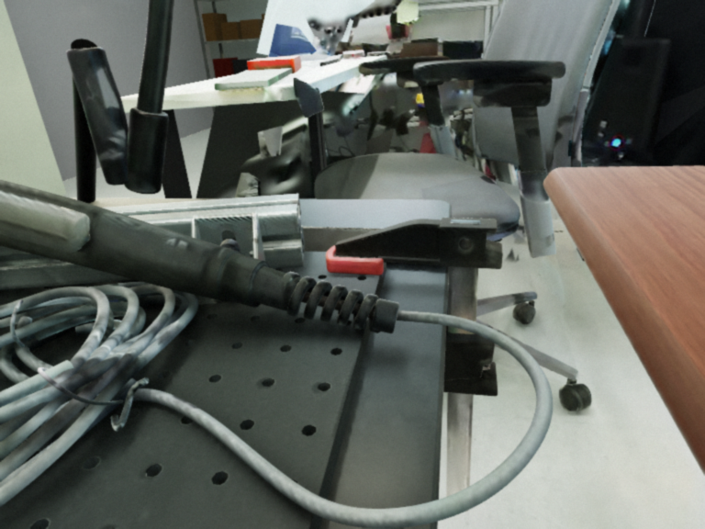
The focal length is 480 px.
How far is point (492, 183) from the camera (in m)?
1.178
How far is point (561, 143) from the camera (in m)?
0.989
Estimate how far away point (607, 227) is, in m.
0.293
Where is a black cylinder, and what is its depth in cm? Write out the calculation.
Location: (87, 235)
Endpoints: (187, 292), (201, 239)
Apparent span = sqrt((201 - 187)^2 + (292 - 239)^2) = 55 px
True span: about 2.7 cm
Depth = focal length * true span / apparent span = 480 * 2.7 / 55 = 23.6 cm
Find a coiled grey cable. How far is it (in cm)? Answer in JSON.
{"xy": [21, 402], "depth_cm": 15.2}
